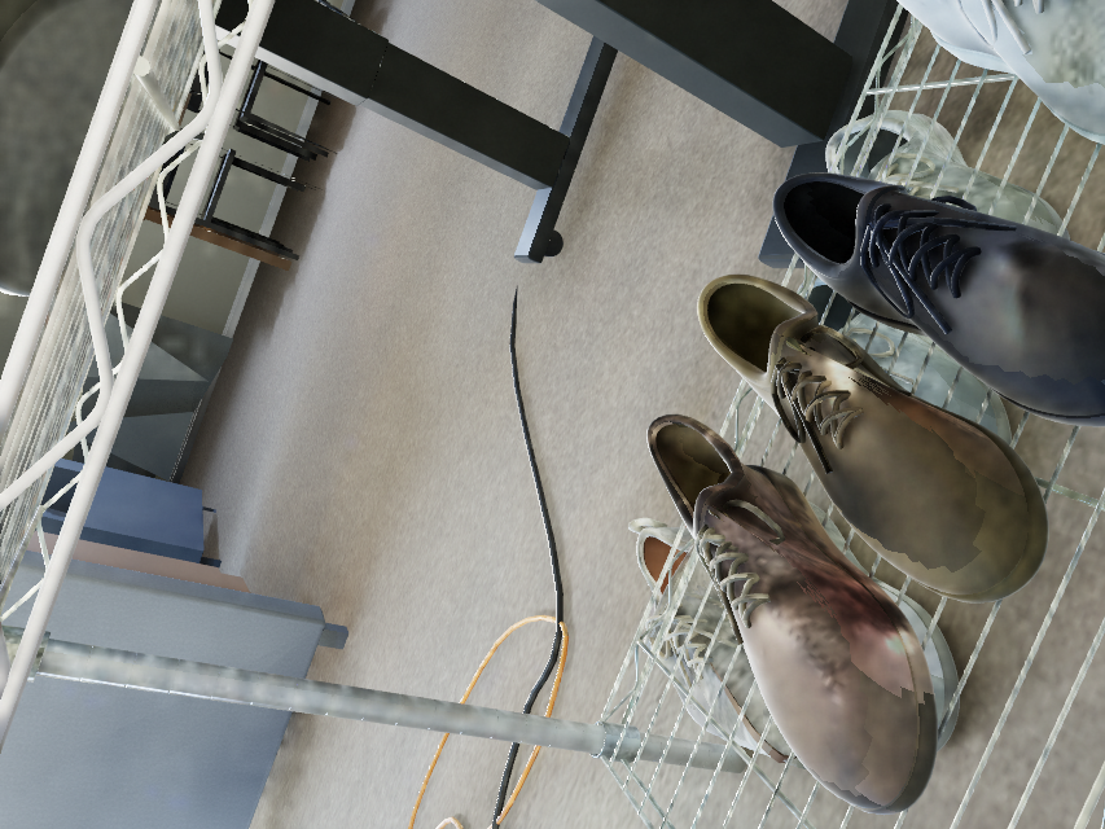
> Is the pinkish-brown shoe at column 862, row 669 more than 12cm wide, edge to edge? True or false?
False
> Estimate the camera's range to the pinkish-brown shoe at column 862, row 669. Round it.
The camera is 48cm from the pinkish-brown shoe at column 862, row 669.
> Estimate the physical length of the pinkish-brown shoe at column 862, row 669 from the picture. Round it.
It comes to about 22cm.
> Please give distance of the pinkish-brown shoe at column 862, row 669 from the dark shoe at column 1103, row 319. Round it.
21cm
